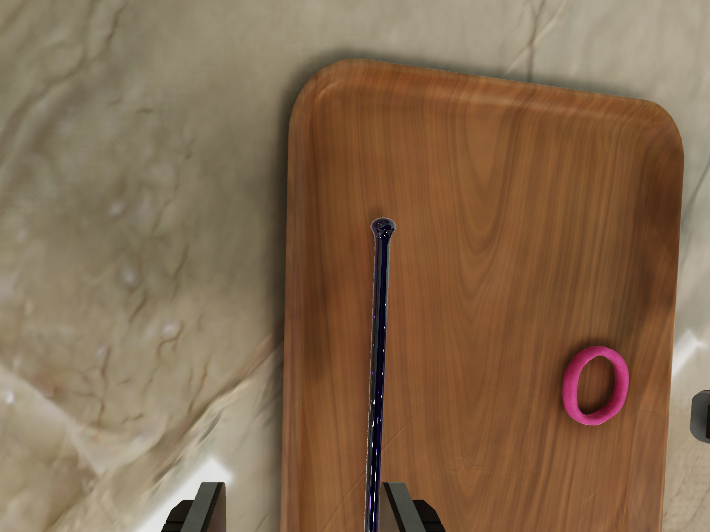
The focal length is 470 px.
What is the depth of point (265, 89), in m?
0.18
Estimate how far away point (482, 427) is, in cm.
22.3
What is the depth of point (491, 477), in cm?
22.7
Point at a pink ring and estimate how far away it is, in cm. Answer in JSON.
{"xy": [612, 404], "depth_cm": 24.2}
